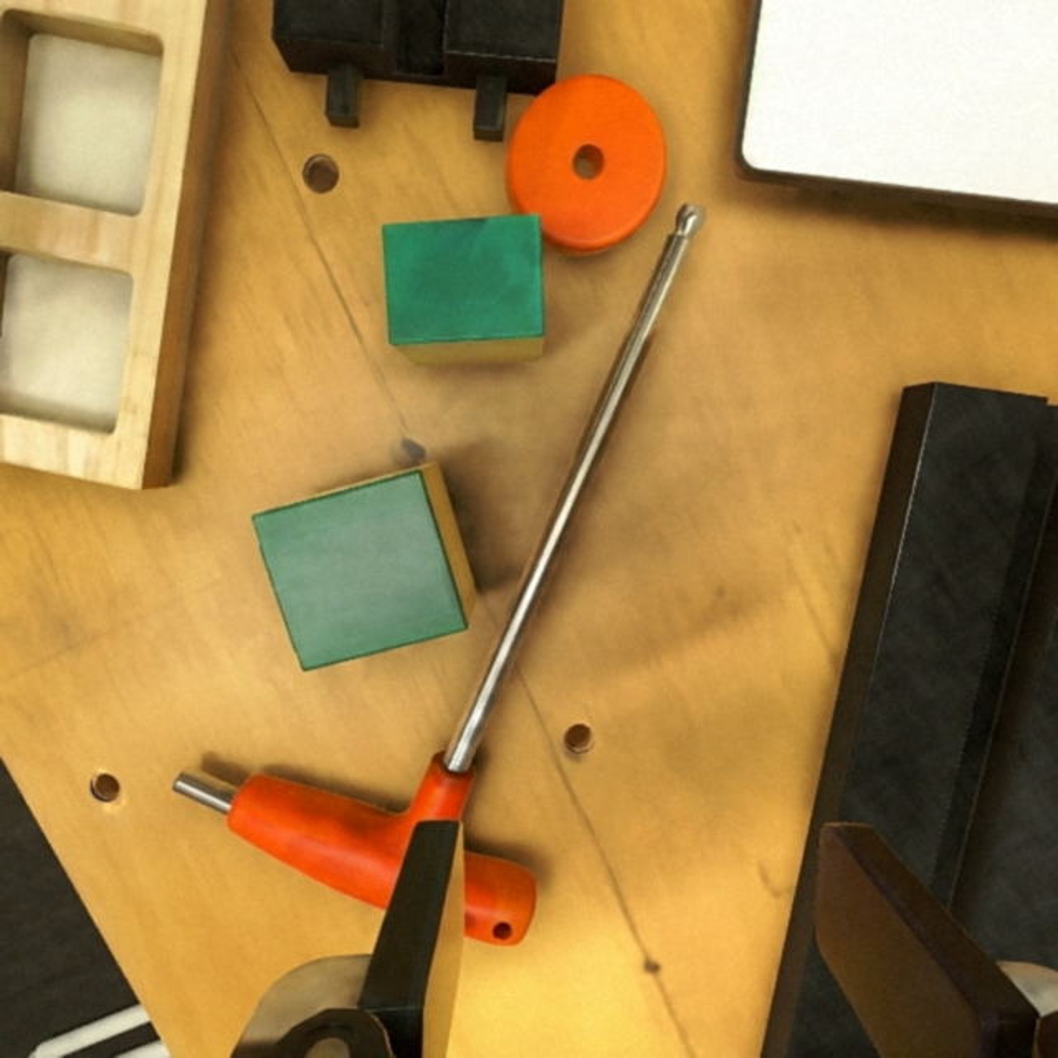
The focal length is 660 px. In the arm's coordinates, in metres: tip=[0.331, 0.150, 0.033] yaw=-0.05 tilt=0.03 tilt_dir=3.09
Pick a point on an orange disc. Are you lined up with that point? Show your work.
Orange disc: pixel (569, 205)
Spot straight below the gripper: (603, 701)
Error right in the image: about -0.011 m
Error up in the image: about 0.123 m
Image right, in the arm's axes = (cos(yaw), sin(yaw)) = (cos(-0.05), sin(-0.05)) = (0.999, -0.050)
Image up, in the arm's axes = (-sin(yaw), cos(yaw)) = (0.050, 0.999)
Move = error right * image right + error up * image up = -0.011 * (0.999, -0.050) + 0.123 * (0.050, 0.999) = (-0.005, 0.123) m
Goal = tip + move = (0.331, 0.150) + (-0.005, 0.123) = (0.326, 0.273) m
Length of the move = sqrt((-0.005)^2 + 0.123^2) = 0.123 m
Lined up (within 0.02 m)? 0.123 >= 0.02, so no
